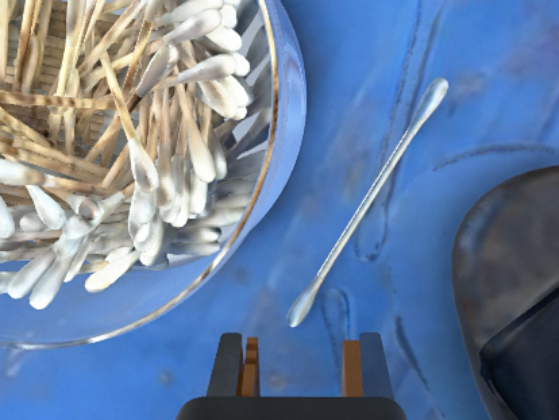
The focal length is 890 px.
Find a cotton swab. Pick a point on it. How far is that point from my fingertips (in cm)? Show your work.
Where the fingertips would meet: pixel (300, 367), depth ≈ 17.2 cm
Cotton swab: pixel (424, 106), depth ≈ 21.2 cm
Ahead = object depth − fingertip depth = 21.2 − 17.2 = 4.0 cm
Right of the fingertips ≈ 2.9 cm
Down from the fingertips ≈ -5.9 cm
Straight-line distance = √(ahead² + right² + down²) = √(4.0² + 2.9² + (-5.9)²) = 7.7 cm
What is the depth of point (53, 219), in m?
0.17
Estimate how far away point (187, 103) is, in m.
0.19
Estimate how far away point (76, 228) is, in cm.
17.5
